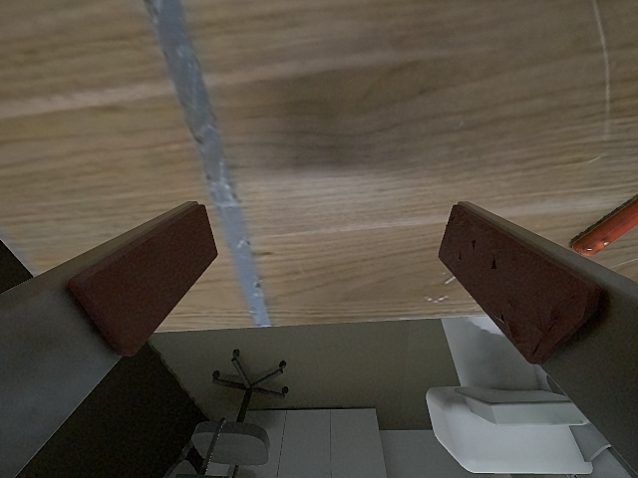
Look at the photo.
The camera is separated from the knife near (589,248) by sixteen centimetres.
Seen from the camera, the spot at (406,47) lies at a depth of twelve centimetres.
The distance from the camera to the spot at (271,308) is twenty-two centimetres.
The estimated depth of the spot at (255,98) from the camera is fourteen centimetres.
The spot at (437,12) sits eleven centimetres from the camera.
